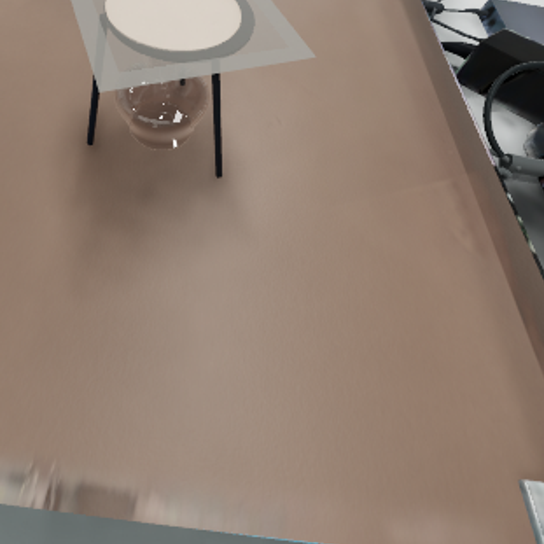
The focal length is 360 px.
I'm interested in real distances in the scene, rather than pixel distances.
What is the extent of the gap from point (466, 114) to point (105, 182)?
1.204 feet

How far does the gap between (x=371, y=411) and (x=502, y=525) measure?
0.261 feet

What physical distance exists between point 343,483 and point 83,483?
0.457 feet

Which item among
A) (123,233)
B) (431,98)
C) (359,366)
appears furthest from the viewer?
(431,98)

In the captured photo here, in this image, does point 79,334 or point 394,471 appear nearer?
point 79,334

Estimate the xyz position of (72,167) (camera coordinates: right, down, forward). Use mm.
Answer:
(-161, -82, 257)

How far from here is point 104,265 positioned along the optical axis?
244mm

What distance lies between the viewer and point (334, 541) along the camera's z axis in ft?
0.800

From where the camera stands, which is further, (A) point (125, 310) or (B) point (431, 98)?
(B) point (431, 98)

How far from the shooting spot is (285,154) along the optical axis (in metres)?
0.318

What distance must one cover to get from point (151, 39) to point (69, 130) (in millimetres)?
148

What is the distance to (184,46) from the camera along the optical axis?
16.8 centimetres

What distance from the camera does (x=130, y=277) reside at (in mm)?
248

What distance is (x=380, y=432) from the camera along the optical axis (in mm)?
267

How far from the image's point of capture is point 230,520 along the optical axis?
23.1 centimetres

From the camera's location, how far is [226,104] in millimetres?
319

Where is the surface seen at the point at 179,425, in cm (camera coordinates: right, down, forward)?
(-5.7, 8.0, 23.4)
